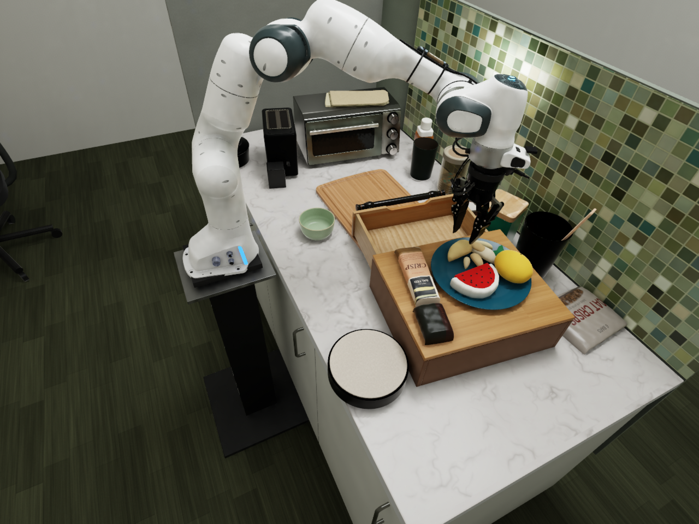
| estimated depth of the beige toy food seen at (x=456, y=251) | 4 ft |
| the black box seen at (x=276, y=178) behind the short round cylinder seen at (x=365, y=367) (depth) | 2 ft |
| point (x=235, y=295)–the wooden drawer box seen at (x=422, y=369) distance | 2 ft |
| sensor-to-silver toaster oven seen at (x=358, y=125) distance | 5 ft |
